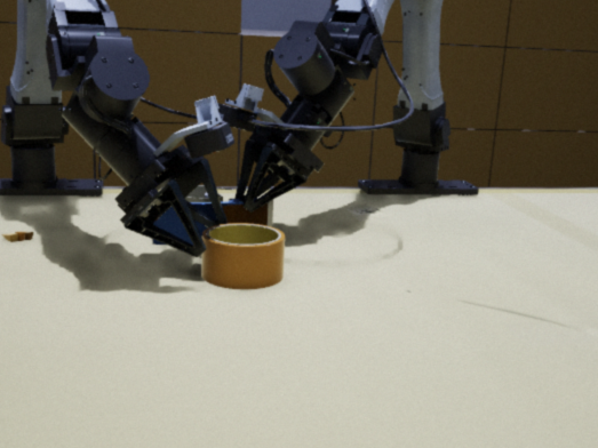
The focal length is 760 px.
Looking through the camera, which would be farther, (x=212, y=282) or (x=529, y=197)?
(x=529, y=197)

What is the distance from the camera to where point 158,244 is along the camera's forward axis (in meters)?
0.946

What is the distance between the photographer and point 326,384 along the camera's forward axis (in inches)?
24.09

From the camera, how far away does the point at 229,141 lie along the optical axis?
795mm

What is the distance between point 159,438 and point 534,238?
0.695 meters

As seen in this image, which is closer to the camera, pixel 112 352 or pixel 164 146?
pixel 112 352

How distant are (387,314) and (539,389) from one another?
0.602 ft

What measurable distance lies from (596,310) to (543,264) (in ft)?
0.495

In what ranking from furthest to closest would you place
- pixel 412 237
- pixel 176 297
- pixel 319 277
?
pixel 412 237, pixel 319 277, pixel 176 297

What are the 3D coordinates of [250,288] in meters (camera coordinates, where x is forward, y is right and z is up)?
(0.811, -0.051, -0.069)

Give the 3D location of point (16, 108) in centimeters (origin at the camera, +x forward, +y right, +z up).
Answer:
(106.9, -39.1, 16.1)

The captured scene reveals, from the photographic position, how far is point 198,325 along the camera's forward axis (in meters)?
0.715

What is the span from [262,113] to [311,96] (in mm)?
67

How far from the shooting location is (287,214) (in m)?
1.120

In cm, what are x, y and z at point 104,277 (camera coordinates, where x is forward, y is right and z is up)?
(82.8, -20.9, -5.7)

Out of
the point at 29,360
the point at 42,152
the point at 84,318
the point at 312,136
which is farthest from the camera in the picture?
the point at 42,152

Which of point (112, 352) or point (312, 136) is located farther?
point (312, 136)

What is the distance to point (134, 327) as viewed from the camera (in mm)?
703

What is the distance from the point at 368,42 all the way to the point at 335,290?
1.121 feet

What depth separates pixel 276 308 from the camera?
2.510ft

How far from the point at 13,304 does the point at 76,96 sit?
220 mm

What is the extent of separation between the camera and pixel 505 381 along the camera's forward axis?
2.072ft

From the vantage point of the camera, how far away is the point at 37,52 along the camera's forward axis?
1.040m
